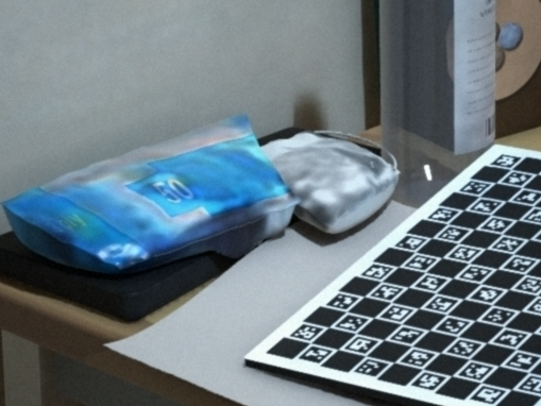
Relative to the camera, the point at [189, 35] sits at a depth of 1.94 m.
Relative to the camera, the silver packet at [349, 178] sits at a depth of 1.84 m.
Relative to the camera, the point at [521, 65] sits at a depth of 2.02 m.
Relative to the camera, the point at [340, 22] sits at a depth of 2.05 m.
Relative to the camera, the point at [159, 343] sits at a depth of 1.68 m.
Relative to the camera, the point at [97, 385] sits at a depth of 1.77 m.
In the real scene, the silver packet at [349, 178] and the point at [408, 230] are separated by 0.09 m, point to point.
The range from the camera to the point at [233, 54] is 1.98 m.
